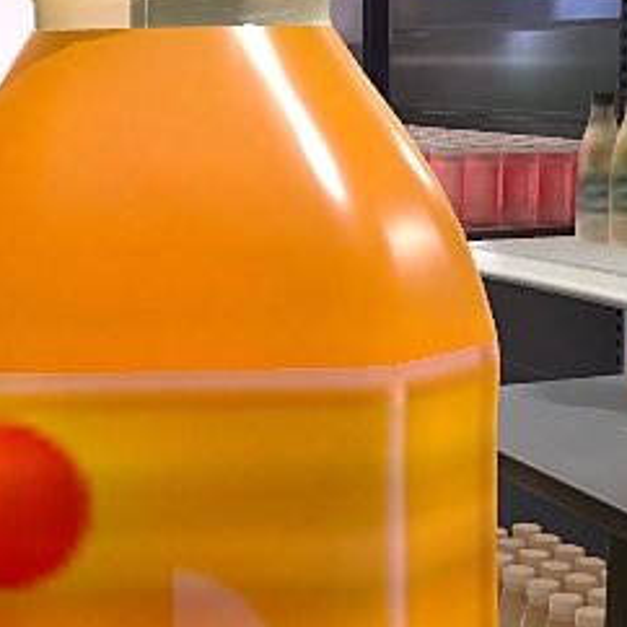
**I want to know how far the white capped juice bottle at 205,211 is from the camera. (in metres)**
About 0.129 metres from the camera.

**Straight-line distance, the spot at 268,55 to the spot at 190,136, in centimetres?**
Around 1.2 centimetres, point to point.

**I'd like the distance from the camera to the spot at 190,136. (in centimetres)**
Roughly 13.2 centimetres.

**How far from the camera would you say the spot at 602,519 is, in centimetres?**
The camera is 70.5 centimetres from the spot at 602,519.

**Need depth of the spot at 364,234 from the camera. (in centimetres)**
13.0 centimetres.

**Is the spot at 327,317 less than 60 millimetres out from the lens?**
no

